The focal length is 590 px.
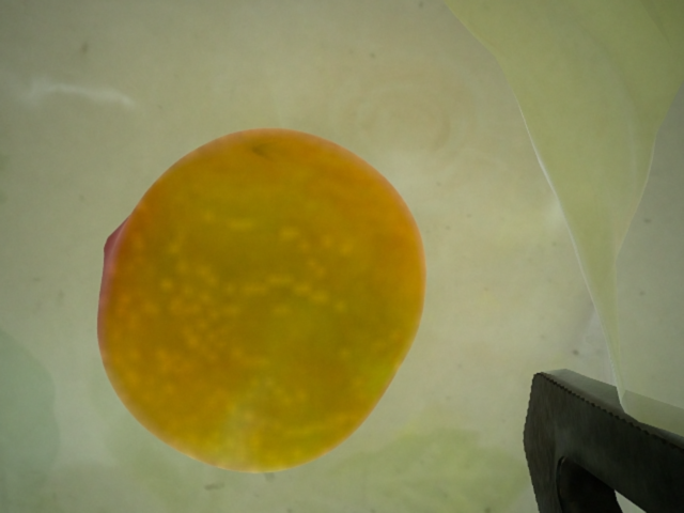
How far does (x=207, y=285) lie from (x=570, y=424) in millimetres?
54

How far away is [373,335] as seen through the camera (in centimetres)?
9.5

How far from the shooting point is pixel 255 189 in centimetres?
9.3

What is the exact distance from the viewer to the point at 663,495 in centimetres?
5.1

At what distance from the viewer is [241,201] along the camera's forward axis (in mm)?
92

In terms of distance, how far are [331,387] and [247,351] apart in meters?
0.015

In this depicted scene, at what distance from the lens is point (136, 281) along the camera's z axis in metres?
0.092

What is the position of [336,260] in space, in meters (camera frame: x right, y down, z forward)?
(-0.001, 0.001, 0.092)

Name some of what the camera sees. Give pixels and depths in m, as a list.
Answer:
- yellow orange peach (216,320): 0.088 m

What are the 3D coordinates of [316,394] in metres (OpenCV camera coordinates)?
(-0.004, 0.022, 0.093)

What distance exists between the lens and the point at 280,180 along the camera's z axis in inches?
3.72

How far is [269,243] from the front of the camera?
90 mm

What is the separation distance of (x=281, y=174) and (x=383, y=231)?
0.019m

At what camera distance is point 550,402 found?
0.251 ft

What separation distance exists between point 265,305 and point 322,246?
0.013m
